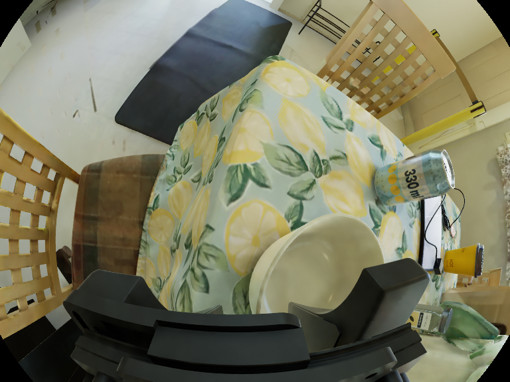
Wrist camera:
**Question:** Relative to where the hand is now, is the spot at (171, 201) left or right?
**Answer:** Going by the photo, left.

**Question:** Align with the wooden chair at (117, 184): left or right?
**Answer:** For the wooden chair at (117, 184), it's left.

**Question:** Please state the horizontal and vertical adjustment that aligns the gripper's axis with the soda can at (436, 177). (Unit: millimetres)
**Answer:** The gripper should go 226mm right and 92mm up.

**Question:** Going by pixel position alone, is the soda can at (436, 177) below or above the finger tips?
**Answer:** In the image, the soda can at (436, 177) is above the finger tips.

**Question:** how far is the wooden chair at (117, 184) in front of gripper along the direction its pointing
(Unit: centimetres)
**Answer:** 29.1cm from the fingertips.

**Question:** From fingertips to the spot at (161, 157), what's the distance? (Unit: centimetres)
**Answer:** Close to 43.3cm.

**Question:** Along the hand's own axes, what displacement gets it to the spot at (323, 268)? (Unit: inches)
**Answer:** Move the gripper 3.1in right, 0.7in down and 2.6in forward.

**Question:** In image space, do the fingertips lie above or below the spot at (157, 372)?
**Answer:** In the photo, the fingertips are above the spot at (157, 372).

